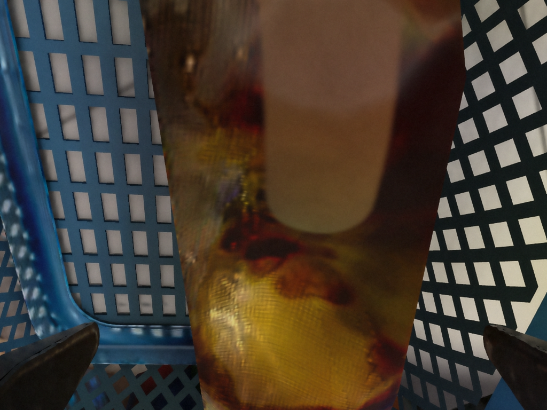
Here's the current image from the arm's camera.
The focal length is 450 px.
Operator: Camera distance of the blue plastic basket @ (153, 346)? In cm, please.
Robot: roughly 33 centimeters
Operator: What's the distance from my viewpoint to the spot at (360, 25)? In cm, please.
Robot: roughly 10 centimeters
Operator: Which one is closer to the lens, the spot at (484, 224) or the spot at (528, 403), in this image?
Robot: the spot at (528, 403)
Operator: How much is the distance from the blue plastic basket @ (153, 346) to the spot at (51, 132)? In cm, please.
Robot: roughly 17 centimeters
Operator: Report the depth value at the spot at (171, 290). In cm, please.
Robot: roughly 31 centimeters
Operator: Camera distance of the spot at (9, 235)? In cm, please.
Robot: roughly 26 centimeters
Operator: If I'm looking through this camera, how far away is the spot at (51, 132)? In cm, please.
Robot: roughly 25 centimeters
